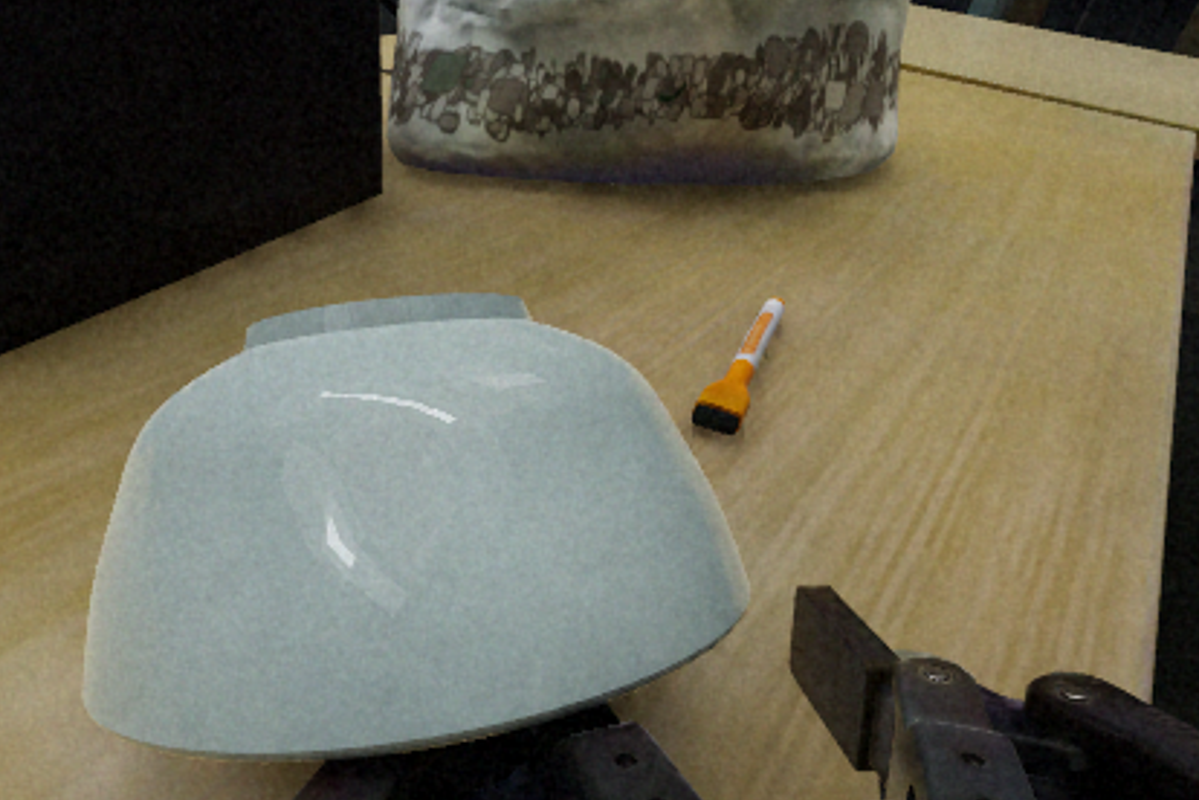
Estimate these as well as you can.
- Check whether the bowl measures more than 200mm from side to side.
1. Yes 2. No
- 2
